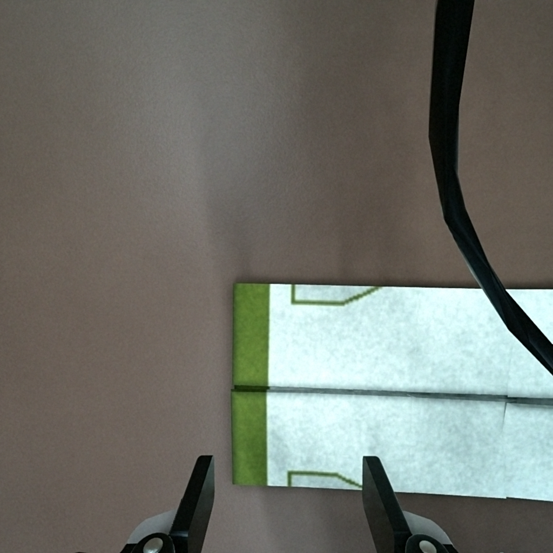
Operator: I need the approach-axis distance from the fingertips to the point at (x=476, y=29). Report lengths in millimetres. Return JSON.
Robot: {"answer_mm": 84}
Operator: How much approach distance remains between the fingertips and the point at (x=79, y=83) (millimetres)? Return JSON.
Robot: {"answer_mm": 98}
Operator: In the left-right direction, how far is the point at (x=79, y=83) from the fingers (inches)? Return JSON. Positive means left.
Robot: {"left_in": 5.9}
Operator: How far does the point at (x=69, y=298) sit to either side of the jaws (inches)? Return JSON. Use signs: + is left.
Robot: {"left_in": 6.5}
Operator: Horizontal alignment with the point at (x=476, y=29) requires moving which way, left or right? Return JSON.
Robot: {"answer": "right"}
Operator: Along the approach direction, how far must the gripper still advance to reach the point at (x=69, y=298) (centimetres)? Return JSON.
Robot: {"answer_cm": 10.0}
